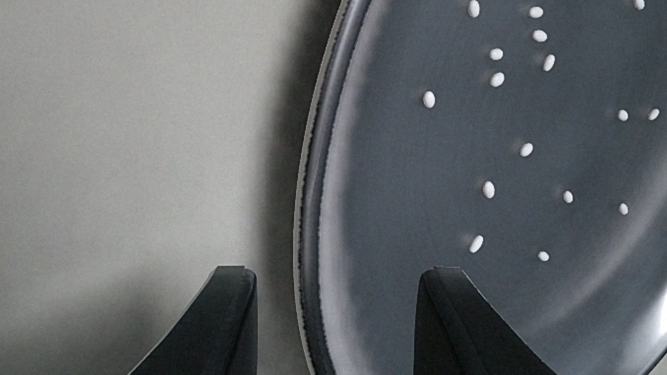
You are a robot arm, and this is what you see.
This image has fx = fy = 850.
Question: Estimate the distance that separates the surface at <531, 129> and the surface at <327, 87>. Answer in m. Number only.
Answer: 0.085

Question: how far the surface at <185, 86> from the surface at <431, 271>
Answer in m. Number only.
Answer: 0.050

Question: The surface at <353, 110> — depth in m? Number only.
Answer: 0.160

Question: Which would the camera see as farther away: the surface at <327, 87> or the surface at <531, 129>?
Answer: surface at <531, 129>

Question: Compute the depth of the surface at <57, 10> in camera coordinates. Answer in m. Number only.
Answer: 0.119

